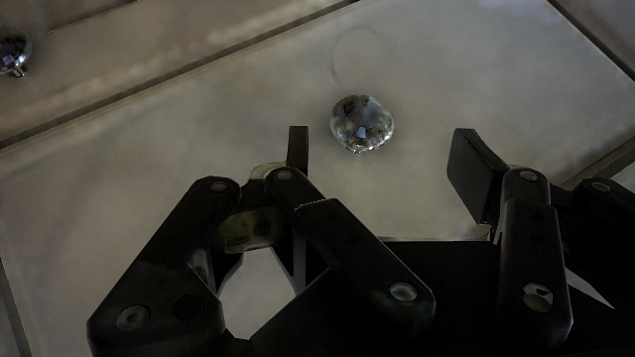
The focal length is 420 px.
1. How far does the spot at pixel <188, 345> lie from the point of view of this shot?
About 0.075 metres
2. How far does the spot at pixel <228, 205> lie from the point of view of this shot?
About 0.112 metres
3. How far does the spot at pixel <559, 345> lie from the point of view of this shot?
About 0.074 metres
4. How far does the spot at pixel <149, 153> lie from the point of view of this shot?
About 0.207 metres
5. How far does the spot at pixel <417, 196> lie from the point of view of this shot?
About 0.206 metres
